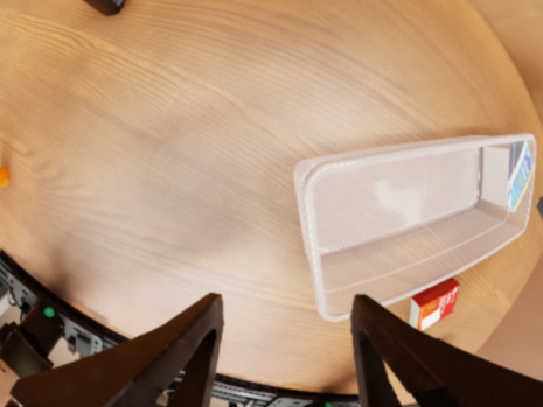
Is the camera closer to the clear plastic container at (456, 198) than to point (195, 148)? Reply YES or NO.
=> NO
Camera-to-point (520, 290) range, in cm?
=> 41.5cm
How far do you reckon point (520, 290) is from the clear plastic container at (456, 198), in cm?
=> 58.4cm
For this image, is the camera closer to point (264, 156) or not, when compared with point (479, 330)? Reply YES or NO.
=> YES
